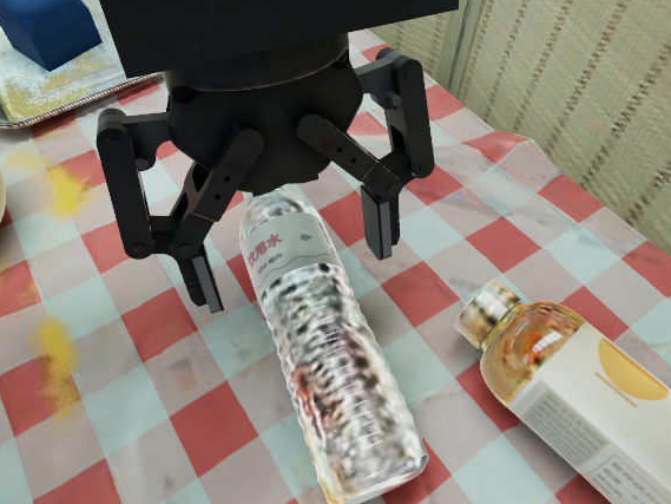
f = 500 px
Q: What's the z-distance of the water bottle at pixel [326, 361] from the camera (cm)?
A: Roughly 26.2 cm
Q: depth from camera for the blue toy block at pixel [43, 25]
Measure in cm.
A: Roughly 44.7 cm
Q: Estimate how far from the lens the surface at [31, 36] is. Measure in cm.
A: Roughly 44.4 cm
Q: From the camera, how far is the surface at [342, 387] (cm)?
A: Roughly 25.3 cm
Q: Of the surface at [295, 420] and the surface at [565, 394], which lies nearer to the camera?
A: The surface at [565, 394]
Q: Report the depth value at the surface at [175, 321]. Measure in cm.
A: Roughly 33.3 cm
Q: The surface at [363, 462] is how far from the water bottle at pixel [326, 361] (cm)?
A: Roughly 5.1 cm
